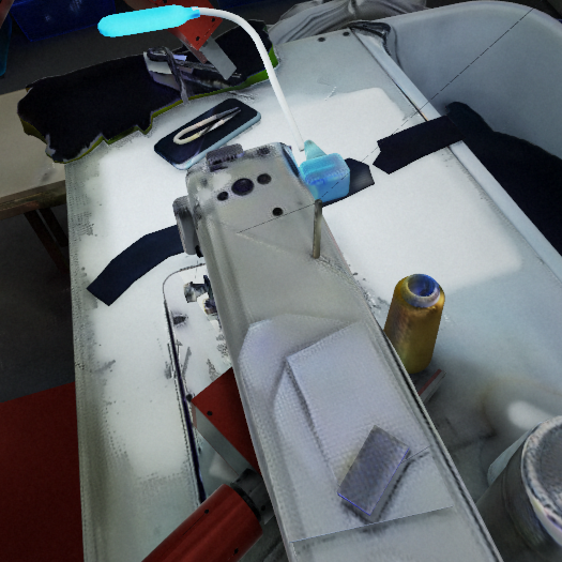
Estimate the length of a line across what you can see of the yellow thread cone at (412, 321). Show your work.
Physical size: about 4.3 cm
Edges: (387, 316), (438, 328)
Size in the image = sqrt((438 - 387)^2 + (328 - 316)^2) = 52 px
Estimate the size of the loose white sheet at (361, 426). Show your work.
Physical size: about 7.7 cm
Edges: (319, 340), (389, 481)
Size in the image = sqrt((389 - 319)^2 + (481 - 340)^2) = 157 px
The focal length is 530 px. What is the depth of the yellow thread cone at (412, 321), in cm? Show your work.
Depth = focal length * physical size / size in the image = 530 * 4.3 / 52 = 43.8 cm
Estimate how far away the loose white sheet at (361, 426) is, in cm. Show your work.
Depth = focal length * physical size / size in the image = 530 * 7.7 / 157 = 26.0 cm
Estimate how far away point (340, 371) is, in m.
0.280
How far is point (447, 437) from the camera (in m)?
0.452
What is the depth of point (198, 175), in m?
0.404
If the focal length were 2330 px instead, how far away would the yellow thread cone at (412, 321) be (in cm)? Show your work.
Depth = focal length * physical size / size in the image = 2330 * 4.3 / 52 = 192.7 cm
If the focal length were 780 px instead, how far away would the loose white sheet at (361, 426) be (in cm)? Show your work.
Depth = focal length * physical size / size in the image = 780 * 7.7 / 157 = 38.3 cm
